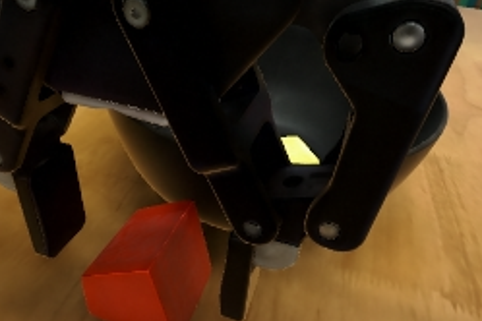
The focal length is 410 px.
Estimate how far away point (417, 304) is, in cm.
18.1
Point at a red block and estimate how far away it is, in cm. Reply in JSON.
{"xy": [163, 246], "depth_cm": 14.4}
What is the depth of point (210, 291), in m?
0.18
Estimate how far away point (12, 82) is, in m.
0.10
